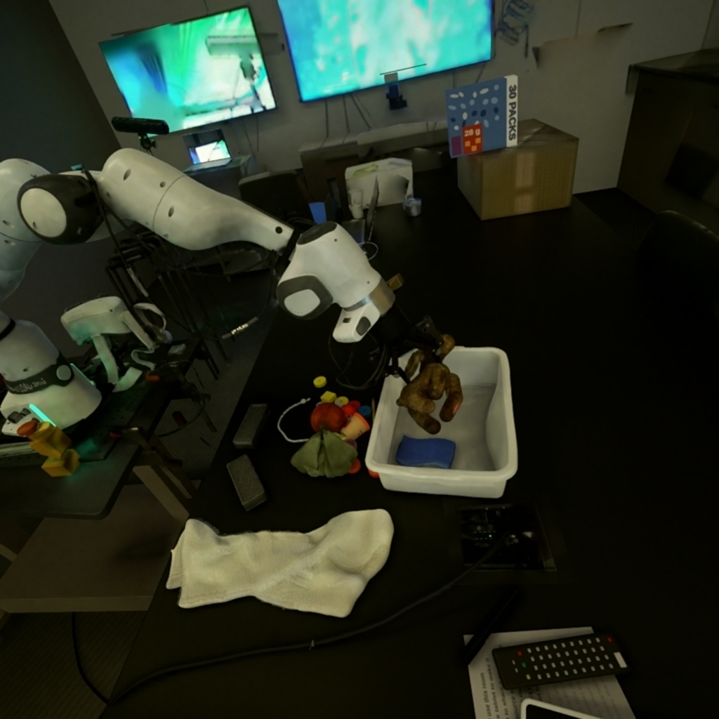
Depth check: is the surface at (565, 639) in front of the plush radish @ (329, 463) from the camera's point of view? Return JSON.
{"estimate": true}
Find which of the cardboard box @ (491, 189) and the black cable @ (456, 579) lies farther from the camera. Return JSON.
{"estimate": "cardboard box"}
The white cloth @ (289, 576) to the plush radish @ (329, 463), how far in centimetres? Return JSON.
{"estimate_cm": 22.7}
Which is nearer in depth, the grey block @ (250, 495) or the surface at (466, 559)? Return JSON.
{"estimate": "surface at (466, 559)"}
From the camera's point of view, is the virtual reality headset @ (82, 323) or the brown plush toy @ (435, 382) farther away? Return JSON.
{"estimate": "virtual reality headset"}
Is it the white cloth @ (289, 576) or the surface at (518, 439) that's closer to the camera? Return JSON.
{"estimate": "white cloth @ (289, 576)"}
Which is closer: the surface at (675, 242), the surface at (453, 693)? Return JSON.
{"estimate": "surface at (453, 693)"}
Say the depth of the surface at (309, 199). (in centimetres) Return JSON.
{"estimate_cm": 235.8}
